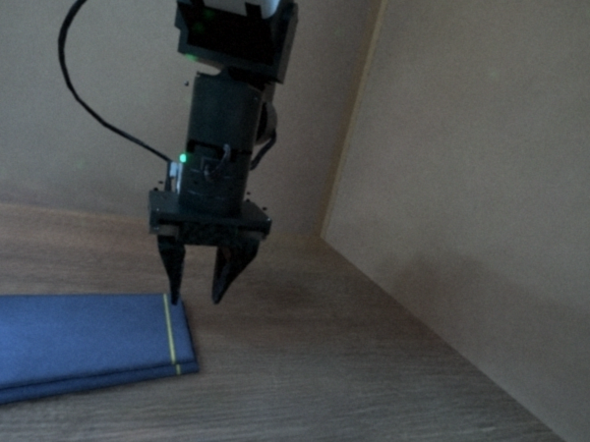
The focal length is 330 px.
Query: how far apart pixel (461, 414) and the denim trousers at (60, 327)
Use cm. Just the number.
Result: 35.1
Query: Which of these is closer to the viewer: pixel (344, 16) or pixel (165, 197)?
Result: pixel (165, 197)
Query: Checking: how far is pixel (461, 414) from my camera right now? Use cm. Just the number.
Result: 29.3
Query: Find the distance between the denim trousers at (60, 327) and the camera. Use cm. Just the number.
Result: 26.5
